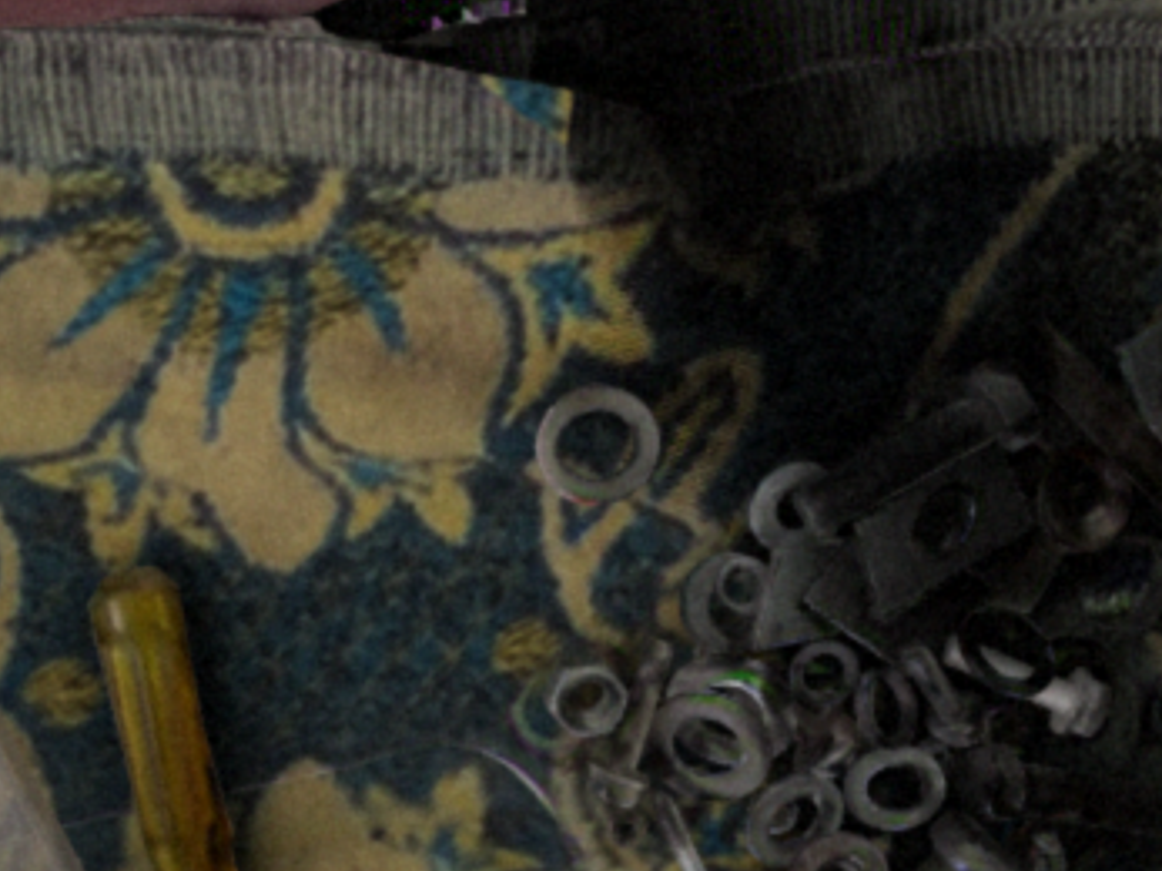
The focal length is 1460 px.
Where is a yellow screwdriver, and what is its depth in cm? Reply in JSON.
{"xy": [179, 745], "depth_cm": 28.2}
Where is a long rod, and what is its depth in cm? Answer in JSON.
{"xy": [1153, 460], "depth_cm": 28.2}
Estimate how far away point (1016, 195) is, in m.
0.280
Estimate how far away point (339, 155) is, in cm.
27.2
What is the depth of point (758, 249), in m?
0.279
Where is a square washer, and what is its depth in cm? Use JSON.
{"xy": [879, 547], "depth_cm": 28.5}
